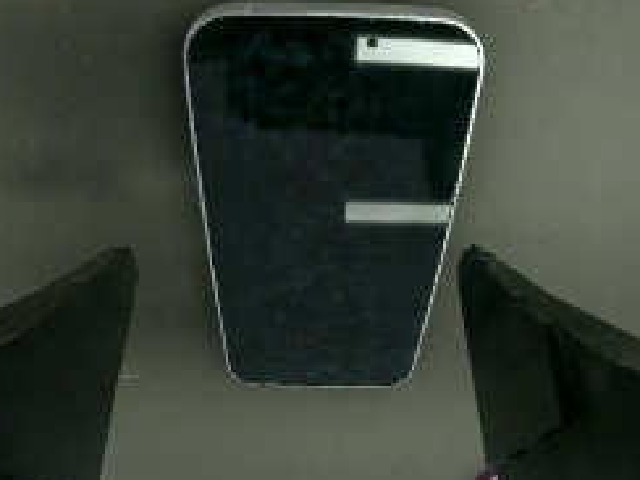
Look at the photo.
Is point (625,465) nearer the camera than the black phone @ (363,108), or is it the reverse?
Point (625,465)
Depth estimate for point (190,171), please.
Roughly 15.5 cm
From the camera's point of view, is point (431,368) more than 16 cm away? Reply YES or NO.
YES
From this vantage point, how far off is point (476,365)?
Roughly 13.3 cm
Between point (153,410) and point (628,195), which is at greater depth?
Point (153,410)
